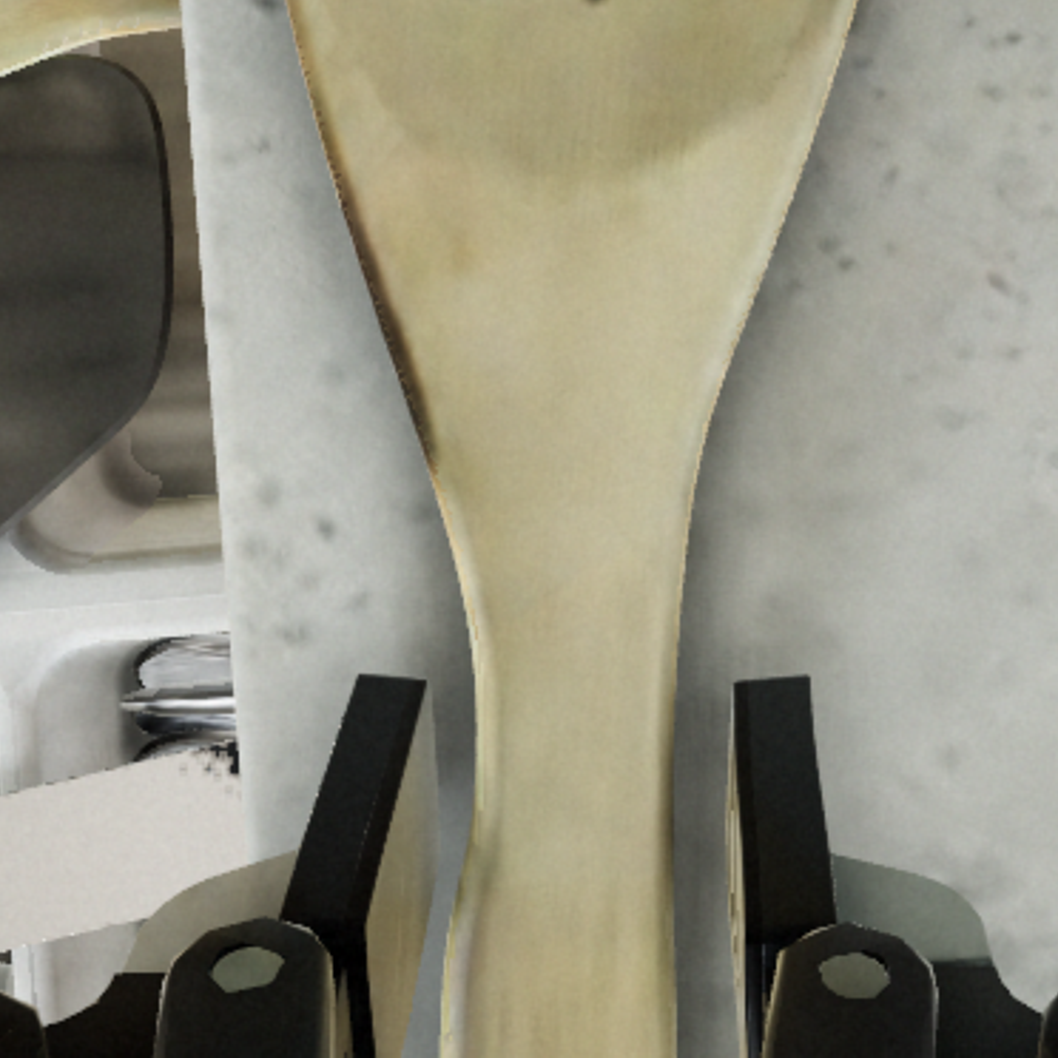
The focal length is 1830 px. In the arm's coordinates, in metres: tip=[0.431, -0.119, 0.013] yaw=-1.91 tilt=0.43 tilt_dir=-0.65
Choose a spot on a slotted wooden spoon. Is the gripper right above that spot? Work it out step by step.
Slotted wooden spoon: pixel (536, 231)
Going straight down, the gripper lands at: (575, 744)
Offset right in the picture ≈ -0.005 m
Offset up in the picture ≈ 0.050 m
Picture right, in the arm's axes = (cos(yaw), sin(yaw)) = (cos(-1.91), sin(-1.91)) = (-0.333, -0.943)
Picture up, in the arm's axes = (-sin(yaw), cos(yaw)) = (0.943, -0.333)
Move = offset right · picture right + offset up · picture up = -0.005 · (-0.333, -0.943) + 0.050 · (0.943, -0.333) = (0.049, -0.012) m
New position = tip + move = (0.431, -0.119) + (0.049, -0.012) = (0.480, -0.131) m
Length of the move = √(0.049² + (-0.012)²) = 0.050 m
Lined up (within 0.02 m)? 0.050 ≥ 0.02, so no
